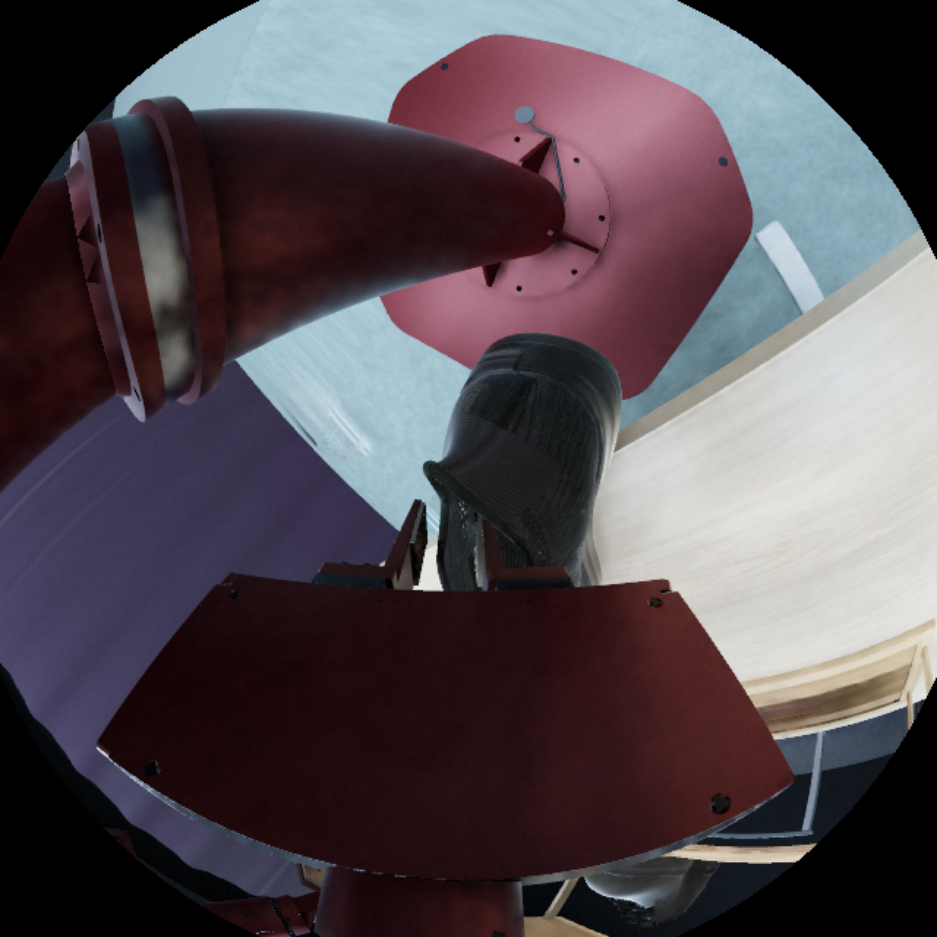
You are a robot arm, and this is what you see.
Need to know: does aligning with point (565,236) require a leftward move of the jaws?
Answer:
No
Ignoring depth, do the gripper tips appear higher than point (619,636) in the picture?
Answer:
Yes.
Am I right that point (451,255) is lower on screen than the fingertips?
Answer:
No.
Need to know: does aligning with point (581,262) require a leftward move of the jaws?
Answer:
No
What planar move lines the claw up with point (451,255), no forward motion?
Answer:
Just 3 millimetres to the left and 151 millimetres up.
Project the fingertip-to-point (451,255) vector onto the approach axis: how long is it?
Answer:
94 millimetres in the pointing direction.
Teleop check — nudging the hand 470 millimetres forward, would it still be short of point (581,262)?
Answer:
No
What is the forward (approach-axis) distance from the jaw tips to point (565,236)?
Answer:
About 265 millimetres.
